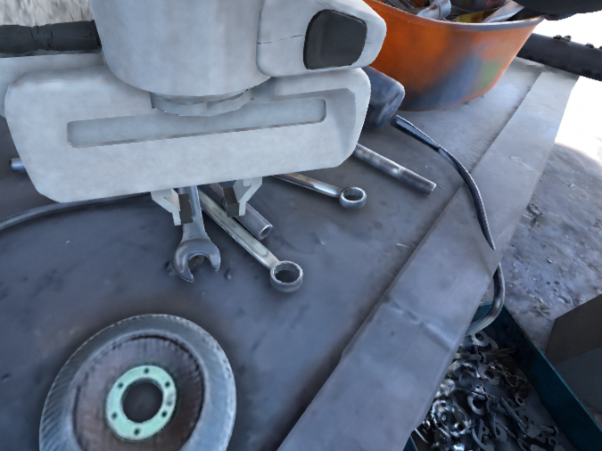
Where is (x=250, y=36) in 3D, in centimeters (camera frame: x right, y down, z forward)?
(-2.2, -7.4, 12.7)

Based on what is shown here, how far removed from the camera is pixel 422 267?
0.276 metres

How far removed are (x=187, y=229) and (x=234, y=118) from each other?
0.354 feet

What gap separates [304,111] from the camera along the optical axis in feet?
0.637

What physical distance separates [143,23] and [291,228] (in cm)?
19.5

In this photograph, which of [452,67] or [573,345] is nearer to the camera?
[452,67]

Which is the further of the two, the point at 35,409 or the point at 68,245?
the point at 68,245

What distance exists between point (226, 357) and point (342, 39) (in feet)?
0.608

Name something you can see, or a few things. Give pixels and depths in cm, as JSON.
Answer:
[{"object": "grey wrench", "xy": [309, 181], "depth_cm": 31.9}, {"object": "silver wrench", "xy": [198, 246], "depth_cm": 24.0}, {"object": "long steel rod", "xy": [404, 174], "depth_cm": 34.9}]

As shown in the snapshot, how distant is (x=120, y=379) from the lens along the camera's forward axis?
173 mm

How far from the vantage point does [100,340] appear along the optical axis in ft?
0.586

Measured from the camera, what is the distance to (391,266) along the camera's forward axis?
0.922ft

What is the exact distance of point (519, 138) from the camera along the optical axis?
44.2 cm

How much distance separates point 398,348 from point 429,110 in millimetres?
352

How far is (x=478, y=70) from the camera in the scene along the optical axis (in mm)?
447

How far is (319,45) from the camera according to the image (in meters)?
0.150

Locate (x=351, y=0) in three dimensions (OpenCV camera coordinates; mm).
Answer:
(20, -101, 154)

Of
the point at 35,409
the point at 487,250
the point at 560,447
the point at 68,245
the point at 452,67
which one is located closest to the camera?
the point at 35,409
